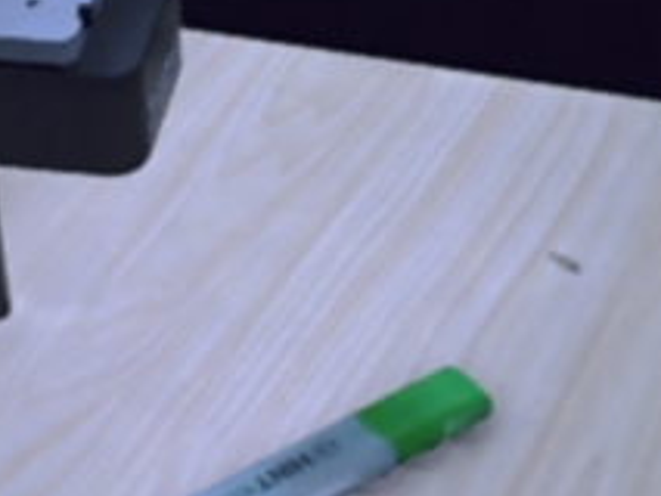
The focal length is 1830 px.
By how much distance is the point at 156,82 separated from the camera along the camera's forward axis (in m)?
0.335

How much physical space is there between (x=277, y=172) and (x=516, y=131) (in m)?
0.096

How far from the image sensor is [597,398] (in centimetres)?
60.1

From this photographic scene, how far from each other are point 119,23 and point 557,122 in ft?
1.382

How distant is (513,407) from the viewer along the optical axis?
60.1 centimetres

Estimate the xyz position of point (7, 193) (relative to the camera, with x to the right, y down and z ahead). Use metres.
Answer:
(-0.129, -0.022, 0.727)

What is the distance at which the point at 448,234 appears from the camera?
67.9cm

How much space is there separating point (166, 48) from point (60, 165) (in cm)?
3.0

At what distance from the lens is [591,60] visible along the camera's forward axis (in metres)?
1.799

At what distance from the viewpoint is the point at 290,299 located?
2.154 feet

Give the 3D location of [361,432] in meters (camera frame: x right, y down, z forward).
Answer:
(0.010, 0.058, 0.578)

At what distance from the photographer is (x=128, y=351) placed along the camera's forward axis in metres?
0.640

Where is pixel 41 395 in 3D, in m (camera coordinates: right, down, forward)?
(-0.099, 0.051, 0.626)

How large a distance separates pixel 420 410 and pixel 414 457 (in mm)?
15

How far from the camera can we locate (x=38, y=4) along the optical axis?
1.058 ft

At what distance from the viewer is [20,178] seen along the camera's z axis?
2.411 ft
